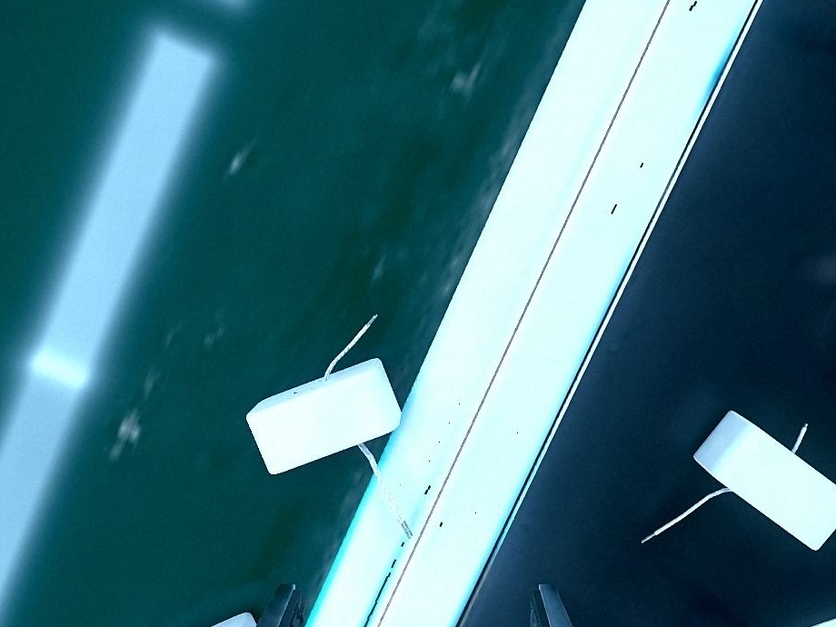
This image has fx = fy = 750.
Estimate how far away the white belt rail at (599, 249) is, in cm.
21.3
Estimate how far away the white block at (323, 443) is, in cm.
20.7
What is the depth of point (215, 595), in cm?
23.1
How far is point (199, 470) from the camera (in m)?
0.23
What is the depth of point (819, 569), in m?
0.23
